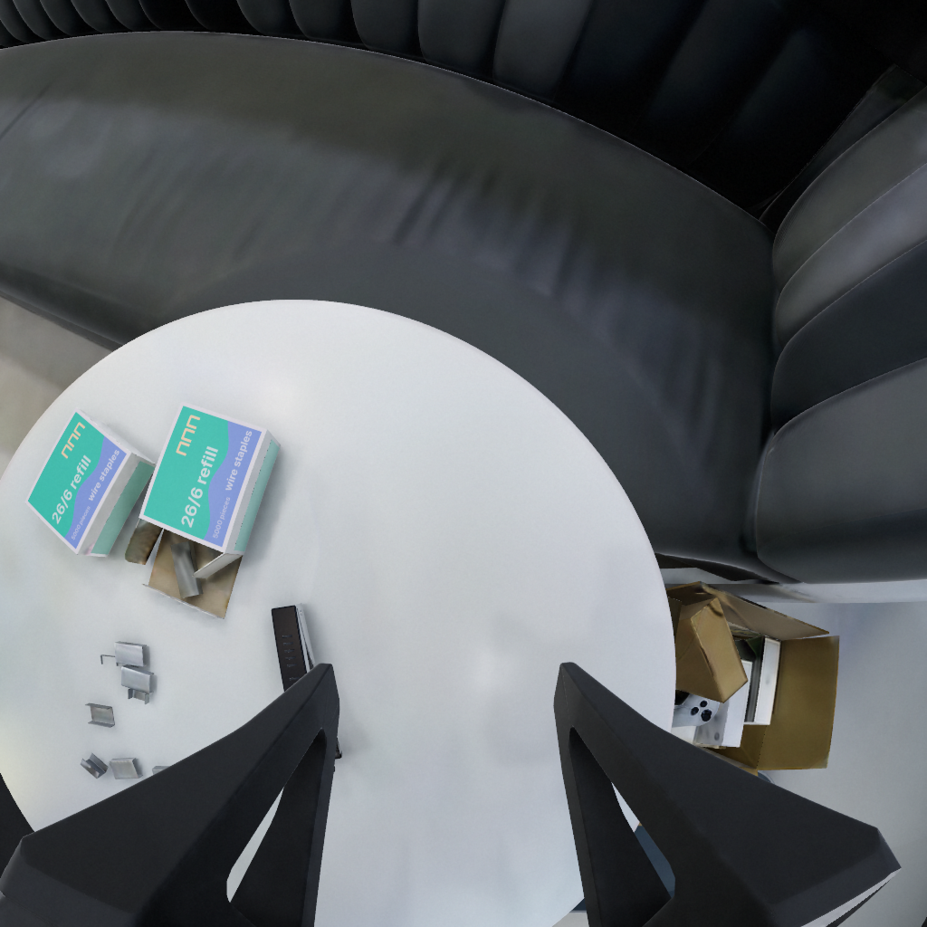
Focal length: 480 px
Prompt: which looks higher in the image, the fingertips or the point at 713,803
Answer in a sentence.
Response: In the image, the fingertips appear higher than the point at 713,803.

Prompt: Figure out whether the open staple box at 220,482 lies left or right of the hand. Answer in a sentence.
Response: Compared with the jaws, the open staple box at 220,482 is off to the left.

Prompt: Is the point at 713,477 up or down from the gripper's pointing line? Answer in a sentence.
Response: To aim directly at the point at 713,477, the end effector must shift, in its own frame, down.

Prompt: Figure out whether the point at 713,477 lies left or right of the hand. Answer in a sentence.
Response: Compared with the jaws, the point at 713,477 is off to the right.

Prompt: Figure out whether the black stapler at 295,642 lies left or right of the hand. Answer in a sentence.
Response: Compared with the jaws, the black stapler at 295,642 is off to the left.

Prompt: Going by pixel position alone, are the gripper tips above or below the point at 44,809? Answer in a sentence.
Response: In the camera image, the gripper tips are above the point at 44,809.

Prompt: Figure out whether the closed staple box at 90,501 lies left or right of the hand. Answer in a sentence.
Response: Compared with the jaws, the closed staple box at 90,501 is off to the left.

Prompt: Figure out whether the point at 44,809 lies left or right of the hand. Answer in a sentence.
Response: Compared with the jaws, the point at 44,809 is off to the left.

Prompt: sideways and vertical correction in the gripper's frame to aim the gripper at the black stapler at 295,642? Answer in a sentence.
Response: Aligning the claw with the black stapler at 295,642 in the gripper's frame takes 3.0 inches left and 3.0 inches down.

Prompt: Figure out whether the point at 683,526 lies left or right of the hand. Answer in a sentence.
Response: Compared with the jaws, the point at 683,526 is off to the right.

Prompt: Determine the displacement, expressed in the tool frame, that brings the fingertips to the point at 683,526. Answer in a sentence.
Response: Using the gripper's own axes, the move from the fingertips to the point at 683,526 is 8.8 inches right, 4.5 inches down and 11.6 inches forward.

